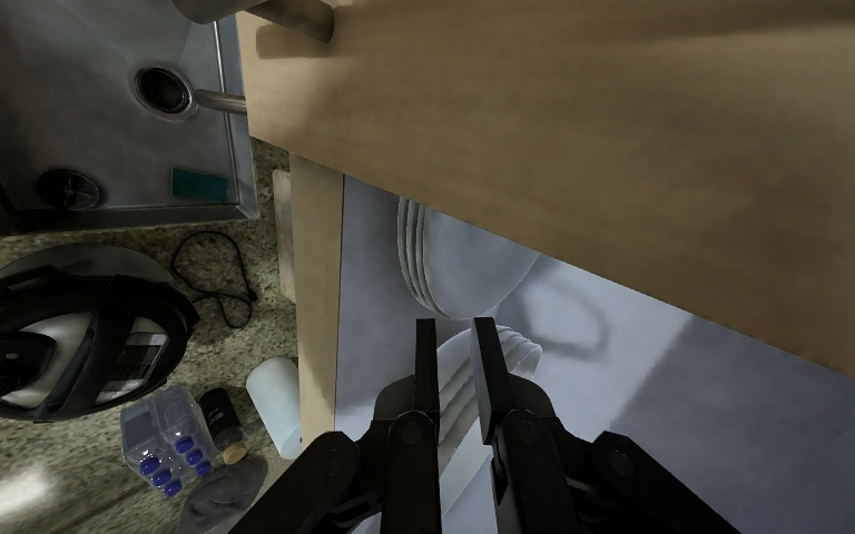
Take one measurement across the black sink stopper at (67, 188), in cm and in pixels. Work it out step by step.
Real size ≈ 8.6 cm
Edge pixels: (61, 208), (74, 170)
Size in pixels = √((74 − 61)² + (208 − 170)²) = 40 px
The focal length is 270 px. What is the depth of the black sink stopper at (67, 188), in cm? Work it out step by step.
Distance = focal length × real size / size in pixels = 270 × 8.6 / 40 = 58.0 cm
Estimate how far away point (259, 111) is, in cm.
13.8
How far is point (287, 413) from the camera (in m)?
0.778
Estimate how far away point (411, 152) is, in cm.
7.4
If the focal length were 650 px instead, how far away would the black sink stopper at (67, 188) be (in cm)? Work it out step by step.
Distance = focal length × real size / size in pixels = 650 × 8.6 / 40 = 139.8 cm
